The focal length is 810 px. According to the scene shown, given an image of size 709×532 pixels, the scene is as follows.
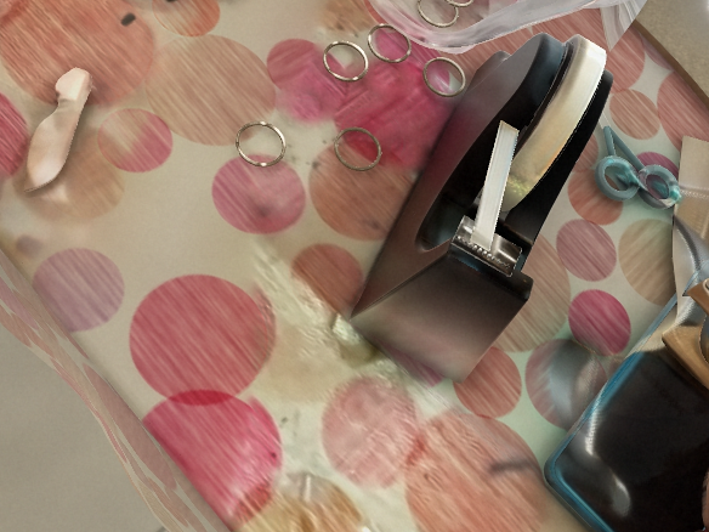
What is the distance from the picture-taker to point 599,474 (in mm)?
373

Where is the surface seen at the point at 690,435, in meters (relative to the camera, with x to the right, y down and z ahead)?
(0.166, 0.083, 0.394)

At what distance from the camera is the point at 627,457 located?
380mm

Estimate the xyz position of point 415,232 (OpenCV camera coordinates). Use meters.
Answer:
(0.027, -0.015, 0.359)

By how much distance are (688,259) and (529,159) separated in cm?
15.9

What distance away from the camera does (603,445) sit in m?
0.379

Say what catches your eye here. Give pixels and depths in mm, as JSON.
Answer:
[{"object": "pale pinkish scrap", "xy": [73, 84], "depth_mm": 375}, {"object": "teal scissors", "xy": [622, 196], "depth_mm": 442}, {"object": "black tape dispenser", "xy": [406, 300], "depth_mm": 338}]

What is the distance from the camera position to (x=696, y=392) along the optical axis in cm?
40.4

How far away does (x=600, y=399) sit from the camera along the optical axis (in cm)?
38.9

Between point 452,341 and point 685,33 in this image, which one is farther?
point 685,33

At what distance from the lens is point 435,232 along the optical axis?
0.358 m

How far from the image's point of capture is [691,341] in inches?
15.94

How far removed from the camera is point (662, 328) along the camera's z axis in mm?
413

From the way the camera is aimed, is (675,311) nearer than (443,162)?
No

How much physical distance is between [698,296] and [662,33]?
7.59 inches

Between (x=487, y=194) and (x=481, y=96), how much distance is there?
11.3cm

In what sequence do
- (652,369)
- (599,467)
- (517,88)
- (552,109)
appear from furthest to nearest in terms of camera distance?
1. (652,369)
2. (599,467)
3. (517,88)
4. (552,109)

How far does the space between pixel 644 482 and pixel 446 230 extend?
154 mm
